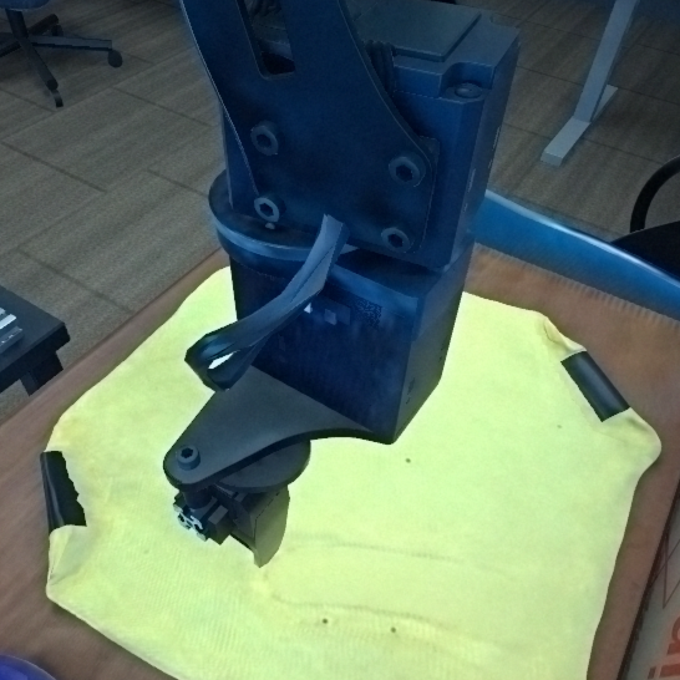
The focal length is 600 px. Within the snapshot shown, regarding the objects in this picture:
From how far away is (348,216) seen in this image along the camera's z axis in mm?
103

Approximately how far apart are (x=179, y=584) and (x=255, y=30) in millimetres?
246

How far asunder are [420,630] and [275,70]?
0.246m

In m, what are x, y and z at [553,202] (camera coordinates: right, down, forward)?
(0.668, -0.425, 1.963)

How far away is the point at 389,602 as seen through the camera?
0.274 meters

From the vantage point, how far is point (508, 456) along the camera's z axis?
1.104ft

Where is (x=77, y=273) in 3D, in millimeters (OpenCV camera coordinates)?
(-691, -173, 1593)

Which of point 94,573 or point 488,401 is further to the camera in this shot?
point 488,401

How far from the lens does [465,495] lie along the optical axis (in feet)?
1.041

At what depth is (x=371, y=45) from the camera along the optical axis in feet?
0.298

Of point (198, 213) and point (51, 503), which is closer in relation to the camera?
point (51, 503)

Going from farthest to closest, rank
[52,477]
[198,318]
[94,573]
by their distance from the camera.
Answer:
[198,318] > [52,477] > [94,573]

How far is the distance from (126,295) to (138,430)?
4.260ft

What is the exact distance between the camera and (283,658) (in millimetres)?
253

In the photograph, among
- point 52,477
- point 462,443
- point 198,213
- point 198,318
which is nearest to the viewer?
point 52,477

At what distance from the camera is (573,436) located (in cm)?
34.9

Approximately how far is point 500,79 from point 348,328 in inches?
2.03

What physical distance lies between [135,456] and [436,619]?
17.6 centimetres

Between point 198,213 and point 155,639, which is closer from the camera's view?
point 155,639

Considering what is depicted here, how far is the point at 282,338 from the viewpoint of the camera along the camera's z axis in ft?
0.460

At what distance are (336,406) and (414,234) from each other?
0.057 m

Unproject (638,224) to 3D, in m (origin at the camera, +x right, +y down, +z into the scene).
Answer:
(0.464, -0.176, 0.977)

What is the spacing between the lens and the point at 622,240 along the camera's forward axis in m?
0.896
